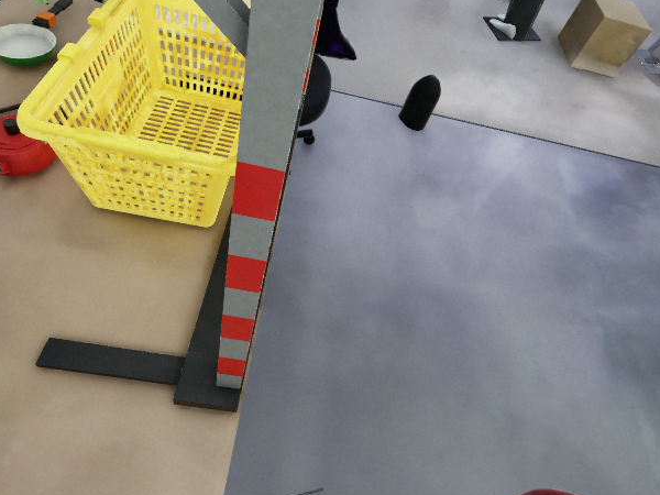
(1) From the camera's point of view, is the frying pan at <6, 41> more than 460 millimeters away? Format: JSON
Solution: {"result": true}
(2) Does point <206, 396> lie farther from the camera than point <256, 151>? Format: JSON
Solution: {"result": true}
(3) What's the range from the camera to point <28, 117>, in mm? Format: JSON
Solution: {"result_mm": 528}
